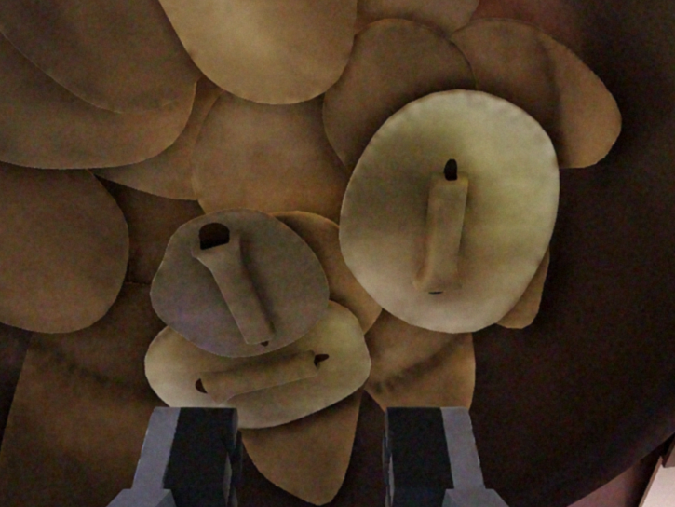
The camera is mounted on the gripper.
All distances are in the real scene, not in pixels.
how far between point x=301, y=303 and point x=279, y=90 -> 2.7 inches
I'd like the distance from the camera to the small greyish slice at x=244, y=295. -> 7.3 inches
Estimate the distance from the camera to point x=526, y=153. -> 6.6 inches
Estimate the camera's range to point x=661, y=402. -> 6.5 inches
